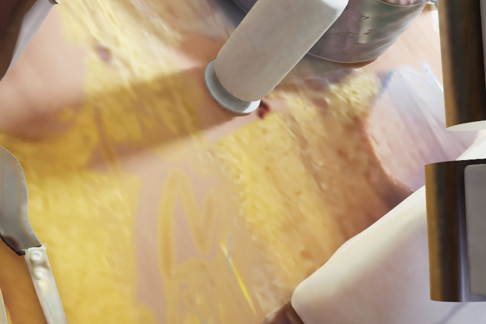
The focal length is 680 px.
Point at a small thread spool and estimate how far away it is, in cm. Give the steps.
Pixel: (276, 36)
Endpoints: (246, 14), (298, 61)
Size in the image = √((298 - 246)² + (61 - 14)²) = 70 px
Physical size ≈ 2.4 cm
Distance from the camera = focal length × physical size / size in the image = 680 × 2.4 / 70 = 23.3 cm
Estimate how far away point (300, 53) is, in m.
0.240
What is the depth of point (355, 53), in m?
0.311
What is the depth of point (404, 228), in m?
0.197
